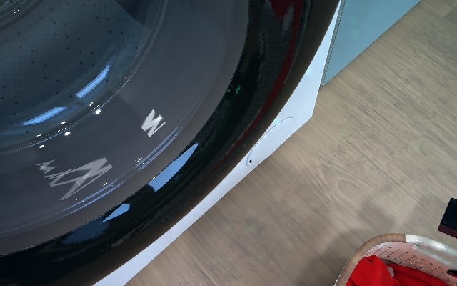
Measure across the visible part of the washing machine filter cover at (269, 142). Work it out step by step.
Physical span ≈ 10.8 cm
Opposite edges: (247, 165), (293, 119)
Apparent span = √((293 - 247)² + (165 - 119)²) = 65 px
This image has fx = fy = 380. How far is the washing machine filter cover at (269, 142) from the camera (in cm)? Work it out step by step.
Distance from the camera = focal length × physical span / apparent span = 380 × 10.8 / 65 = 63.1 cm
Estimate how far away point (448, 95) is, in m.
0.729
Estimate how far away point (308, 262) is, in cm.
64.0
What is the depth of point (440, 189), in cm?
66.5
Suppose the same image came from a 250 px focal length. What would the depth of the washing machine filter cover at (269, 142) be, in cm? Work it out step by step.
Distance from the camera = focal length × physical span / apparent span = 250 × 10.8 / 65 = 41.5 cm
